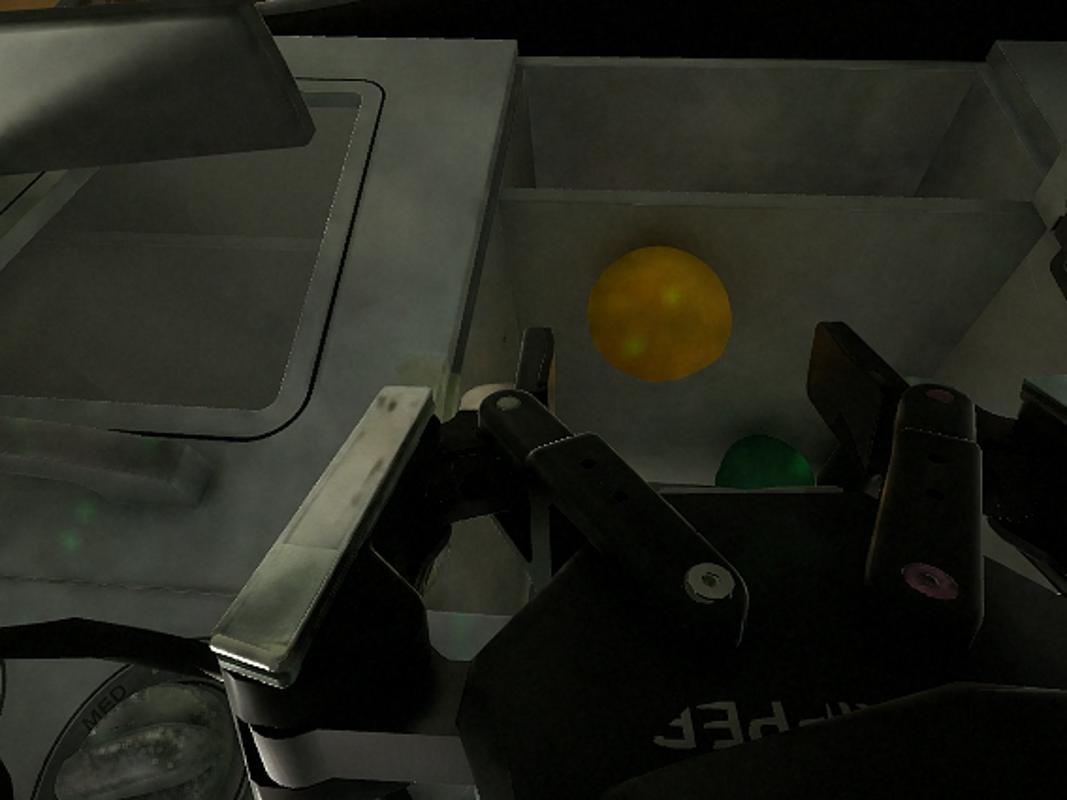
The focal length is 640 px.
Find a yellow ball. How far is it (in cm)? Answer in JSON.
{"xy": [650, 311], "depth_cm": 26.7}
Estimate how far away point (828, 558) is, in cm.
8.6
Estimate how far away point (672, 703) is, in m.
0.067
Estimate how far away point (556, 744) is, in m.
0.064
